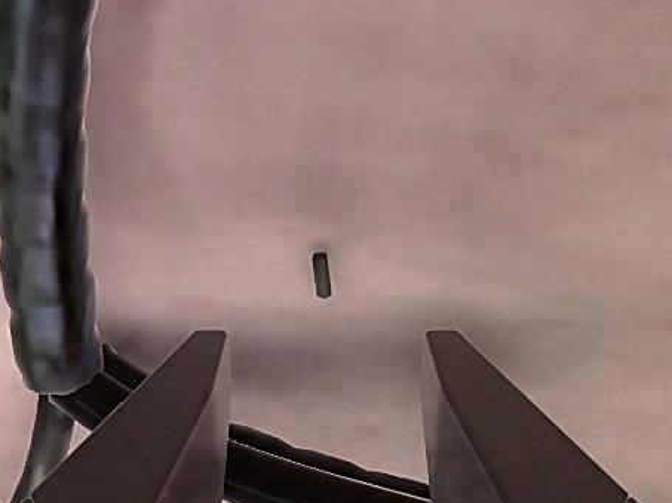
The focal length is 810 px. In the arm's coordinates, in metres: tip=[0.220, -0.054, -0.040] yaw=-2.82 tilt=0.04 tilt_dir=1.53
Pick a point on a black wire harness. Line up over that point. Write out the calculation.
Black wire harness: at (40, 116)
Where the gripper would land: (326, 281)
Gap right in the picture ≈ -0.034 m
Gap up in the picture ≈ 0.031 m
Picture right, in the arm's axes = (cos(yaw), sin(yaw)) = (cos(-2.82), sin(-2.82)) = (-0.949, -0.316)
Picture up, in the arm's axes = (-sin(yaw), cos(yaw)) = (0.316, -0.949)
Move = gap right × picture right + gap up × picture up = -0.034 × (-0.949, -0.316) + 0.031 × (0.316, -0.949) = (0.042, -0.019) m
Goal = tip + move = (0.220, -0.054) + (0.042, -0.019) = (0.262, -0.073) m
Distance to move = √(0.042² + (-0.019)²) = 0.046 m
Already lined up (within 0.02 m)? 0.046 ≥ 0.02, so no
